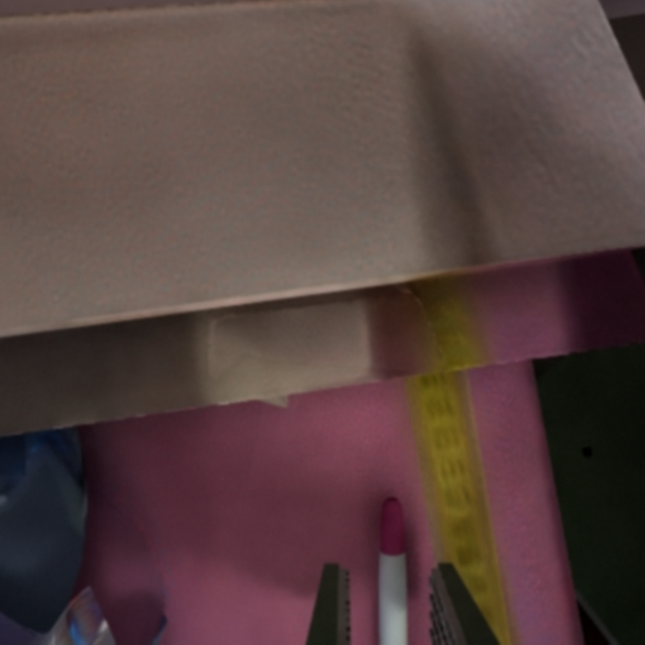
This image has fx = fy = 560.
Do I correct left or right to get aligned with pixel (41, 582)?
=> left
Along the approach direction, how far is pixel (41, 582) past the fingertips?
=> 0.6 in ahead.
